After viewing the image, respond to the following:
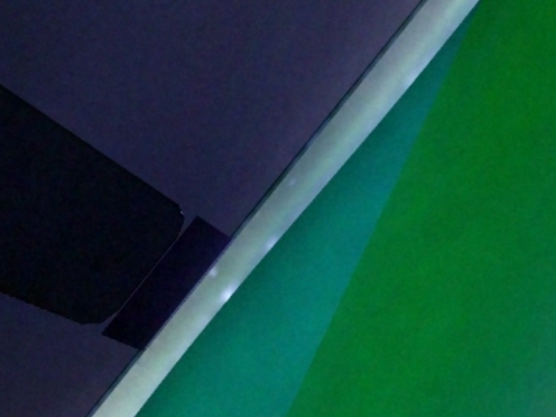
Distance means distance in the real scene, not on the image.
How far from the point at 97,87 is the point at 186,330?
0.210 ft

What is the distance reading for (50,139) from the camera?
11.2cm

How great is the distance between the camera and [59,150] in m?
0.114

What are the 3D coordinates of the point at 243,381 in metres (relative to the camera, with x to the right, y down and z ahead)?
(-0.008, 0.042, 0.189)

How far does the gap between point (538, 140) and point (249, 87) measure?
0.111 metres

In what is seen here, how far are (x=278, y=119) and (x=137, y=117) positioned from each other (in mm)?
29

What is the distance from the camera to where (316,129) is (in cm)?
14.8

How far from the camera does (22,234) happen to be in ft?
0.386

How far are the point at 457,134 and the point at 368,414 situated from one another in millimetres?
85

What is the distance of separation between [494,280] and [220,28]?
0.452ft

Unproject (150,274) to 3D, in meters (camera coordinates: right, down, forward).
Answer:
(-0.023, 0.012, 0.139)

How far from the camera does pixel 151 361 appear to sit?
159 mm

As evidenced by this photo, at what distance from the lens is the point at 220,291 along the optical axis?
0.527 ft

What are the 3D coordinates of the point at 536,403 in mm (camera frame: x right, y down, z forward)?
(90, 68, 268)

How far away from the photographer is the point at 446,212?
0.668 feet

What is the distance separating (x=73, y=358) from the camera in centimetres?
13.8

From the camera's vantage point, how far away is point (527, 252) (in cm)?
23.0
